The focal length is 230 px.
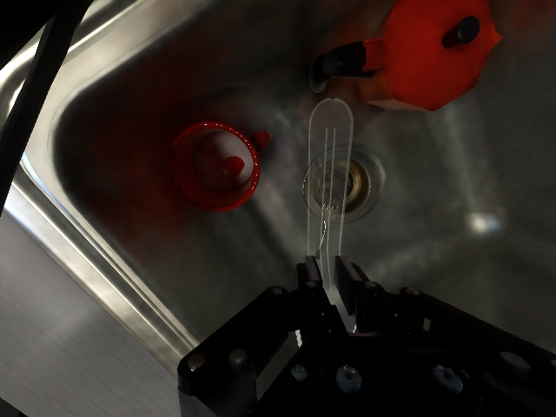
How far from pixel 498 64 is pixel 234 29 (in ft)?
0.87

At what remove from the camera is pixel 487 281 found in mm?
291

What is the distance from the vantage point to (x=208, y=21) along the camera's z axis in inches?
4.63

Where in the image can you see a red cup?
[219,202]

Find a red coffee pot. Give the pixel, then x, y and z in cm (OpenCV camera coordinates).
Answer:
[456,36], at (13.6, -13.1, 17.3)

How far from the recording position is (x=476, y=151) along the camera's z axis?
30.1 cm

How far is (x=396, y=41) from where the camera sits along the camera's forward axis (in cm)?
19.4

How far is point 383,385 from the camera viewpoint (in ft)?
0.22

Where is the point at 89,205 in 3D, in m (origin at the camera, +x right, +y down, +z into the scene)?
(-0.116, -0.002, 0.140)

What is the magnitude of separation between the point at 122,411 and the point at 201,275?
0.12m

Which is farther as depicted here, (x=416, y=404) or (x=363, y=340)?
(x=363, y=340)

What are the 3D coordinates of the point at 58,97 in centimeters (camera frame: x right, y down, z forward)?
(-11.3, -5.7, 11.7)

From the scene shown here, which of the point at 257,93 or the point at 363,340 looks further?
the point at 257,93

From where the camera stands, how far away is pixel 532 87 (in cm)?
21.3

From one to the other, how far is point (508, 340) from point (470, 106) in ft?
0.99

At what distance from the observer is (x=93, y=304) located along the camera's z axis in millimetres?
153

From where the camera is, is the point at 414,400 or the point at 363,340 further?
the point at 363,340

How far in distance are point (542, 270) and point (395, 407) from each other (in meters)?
0.35

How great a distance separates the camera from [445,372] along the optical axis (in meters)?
0.06
